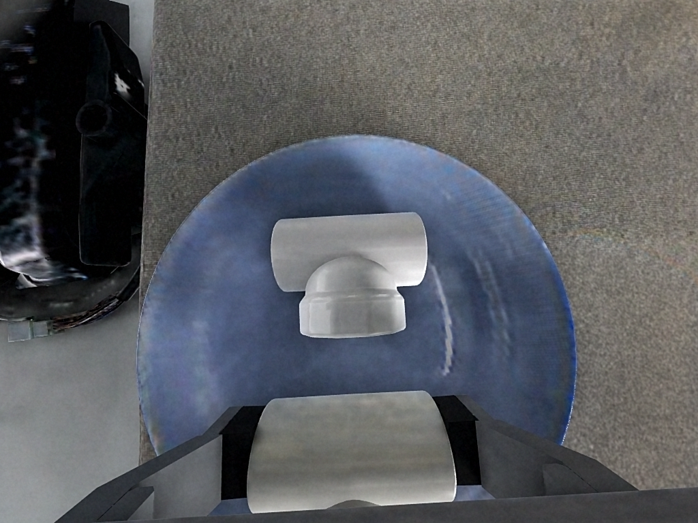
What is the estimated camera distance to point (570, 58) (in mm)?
134

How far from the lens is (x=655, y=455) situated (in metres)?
0.11

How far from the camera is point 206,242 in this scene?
104 mm

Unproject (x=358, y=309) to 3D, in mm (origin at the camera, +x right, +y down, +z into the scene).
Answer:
(3, 17, 72)

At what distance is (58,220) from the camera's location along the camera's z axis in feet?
0.42

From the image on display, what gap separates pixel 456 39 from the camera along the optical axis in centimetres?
13.5

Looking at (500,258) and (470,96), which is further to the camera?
(470,96)

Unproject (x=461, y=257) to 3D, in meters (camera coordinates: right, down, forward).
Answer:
(0.062, -0.002, 0.113)

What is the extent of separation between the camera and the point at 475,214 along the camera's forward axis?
106 millimetres

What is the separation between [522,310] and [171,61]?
0.851 ft

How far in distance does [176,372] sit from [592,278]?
23.3 cm

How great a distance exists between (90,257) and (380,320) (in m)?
0.19

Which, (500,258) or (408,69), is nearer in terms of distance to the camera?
(500,258)

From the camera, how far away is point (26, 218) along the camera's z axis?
0.12 m

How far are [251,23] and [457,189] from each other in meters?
0.17

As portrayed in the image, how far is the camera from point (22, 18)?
0.13 metres
